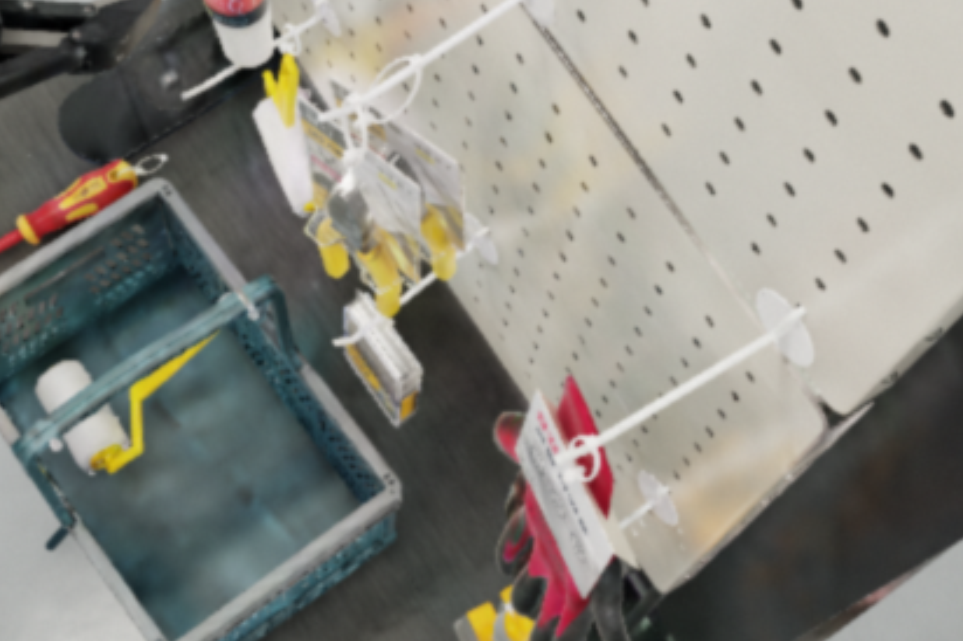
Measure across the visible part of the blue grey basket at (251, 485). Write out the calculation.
Physical span ≈ 32.8 cm
Edge pixels: (56, 238), (306, 605)
Span in the image = √((306 − 56)² + (605 − 238)²) = 444 px
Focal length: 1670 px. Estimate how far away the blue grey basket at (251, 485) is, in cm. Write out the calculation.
Distance = focal length × physical span / span in the image = 1670 × 32.8 / 444 = 123.4 cm
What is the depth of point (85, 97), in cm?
140.4
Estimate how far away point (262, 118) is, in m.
1.144
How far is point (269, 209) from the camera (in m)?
1.385
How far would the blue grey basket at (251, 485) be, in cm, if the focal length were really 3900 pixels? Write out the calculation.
Distance = focal length × physical span / span in the image = 3900 × 32.8 / 444 = 288.1 cm
